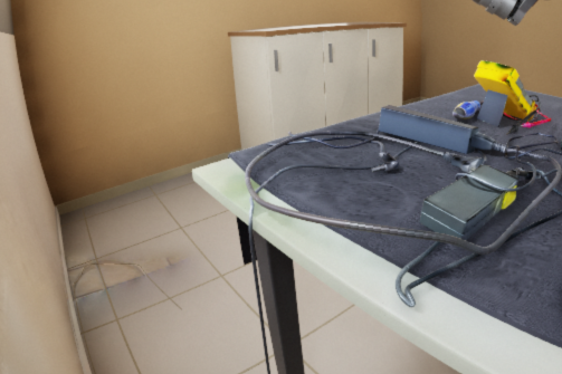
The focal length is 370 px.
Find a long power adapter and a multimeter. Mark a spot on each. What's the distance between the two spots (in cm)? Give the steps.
Long power adapter: at (453, 135), depth ~ 46.5 cm
Multimeter: at (510, 87), depth ~ 51.6 cm
Gap across the image ~ 14.7 cm
Depth gap = 51.6 - 46.5 = 5.1 cm
Distance = sqrt(gap across the image**2 + depth gap**2) = sqrt(14.7**2 + 5.1**2) = 15.6 cm
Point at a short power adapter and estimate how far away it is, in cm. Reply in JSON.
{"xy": [463, 217], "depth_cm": 27.9}
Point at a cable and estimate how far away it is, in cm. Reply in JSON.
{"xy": [390, 164], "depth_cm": 41.5}
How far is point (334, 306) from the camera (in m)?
1.194
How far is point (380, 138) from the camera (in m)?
0.525
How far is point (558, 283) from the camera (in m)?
0.222
